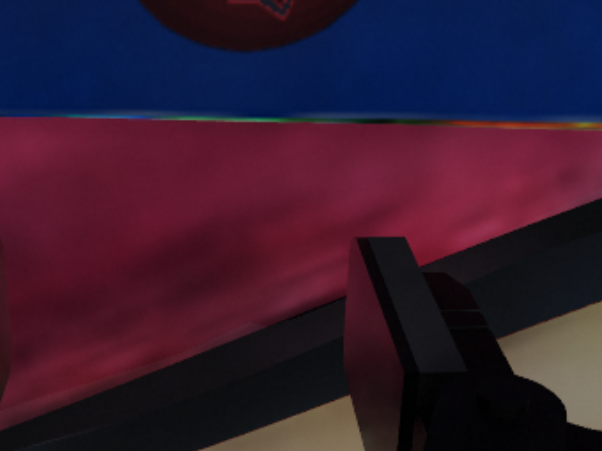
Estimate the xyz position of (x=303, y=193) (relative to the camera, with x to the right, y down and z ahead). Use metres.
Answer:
(0.000, -0.005, 0.171)

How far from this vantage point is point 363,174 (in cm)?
17.1

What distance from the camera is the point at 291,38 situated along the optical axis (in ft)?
0.37

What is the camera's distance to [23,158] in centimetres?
16.5

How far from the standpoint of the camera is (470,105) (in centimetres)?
11.7

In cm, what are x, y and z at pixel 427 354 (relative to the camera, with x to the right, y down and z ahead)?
(1.3, 1.4, 11.1)

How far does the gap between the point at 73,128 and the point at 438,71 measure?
2.79 inches

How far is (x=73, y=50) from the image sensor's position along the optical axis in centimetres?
11.2

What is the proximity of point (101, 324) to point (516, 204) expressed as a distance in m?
0.07

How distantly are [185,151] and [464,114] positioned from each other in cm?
6.2

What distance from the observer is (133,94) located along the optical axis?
11.4cm

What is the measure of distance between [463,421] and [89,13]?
0.06 m

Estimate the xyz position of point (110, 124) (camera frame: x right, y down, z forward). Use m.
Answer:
(-0.031, -0.016, 0.165)

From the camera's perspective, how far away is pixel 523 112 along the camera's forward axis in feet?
0.39

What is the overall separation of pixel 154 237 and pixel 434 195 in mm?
47

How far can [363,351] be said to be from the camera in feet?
0.43

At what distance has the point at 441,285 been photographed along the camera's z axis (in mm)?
135
